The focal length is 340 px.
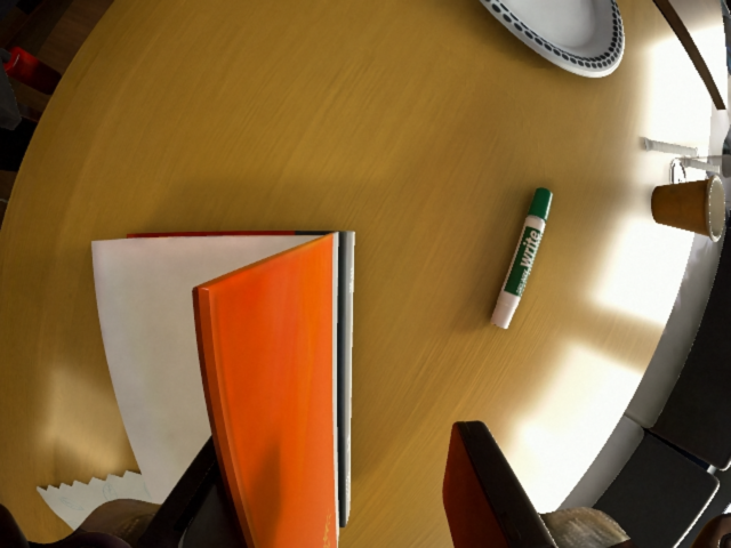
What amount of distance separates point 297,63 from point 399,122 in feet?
0.284

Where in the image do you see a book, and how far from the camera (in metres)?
(217, 322), 0.037 metres

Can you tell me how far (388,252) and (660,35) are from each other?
0.587m

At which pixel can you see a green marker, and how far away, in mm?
(538, 223), 252 mm

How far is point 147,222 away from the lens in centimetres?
20.0

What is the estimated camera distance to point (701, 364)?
2.901 ft

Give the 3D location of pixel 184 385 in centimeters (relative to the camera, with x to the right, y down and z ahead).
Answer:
(-11.1, 6.8, 17.9)

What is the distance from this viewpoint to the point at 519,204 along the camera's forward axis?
0.265 meters

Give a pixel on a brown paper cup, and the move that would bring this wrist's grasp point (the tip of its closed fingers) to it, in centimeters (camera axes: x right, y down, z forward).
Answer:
(698, 208), offset (37.3, -11.2, 17.6)

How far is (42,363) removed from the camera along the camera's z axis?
7.43 inches

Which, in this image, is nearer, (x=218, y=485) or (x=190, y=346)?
(x=218, y=485)

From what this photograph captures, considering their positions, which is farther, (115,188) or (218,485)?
(115,188)

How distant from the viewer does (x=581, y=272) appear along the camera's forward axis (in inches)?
11.70

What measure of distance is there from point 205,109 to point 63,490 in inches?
15.92

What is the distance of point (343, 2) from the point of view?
0.203 meters

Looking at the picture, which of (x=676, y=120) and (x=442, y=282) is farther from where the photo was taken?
(x=676, y=120)

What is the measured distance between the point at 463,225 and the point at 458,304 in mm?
63

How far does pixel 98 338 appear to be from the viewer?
0.201 m

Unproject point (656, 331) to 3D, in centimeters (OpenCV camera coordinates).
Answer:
(42.7, 8.5, 36.2)

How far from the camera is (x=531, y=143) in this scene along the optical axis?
0.850ft
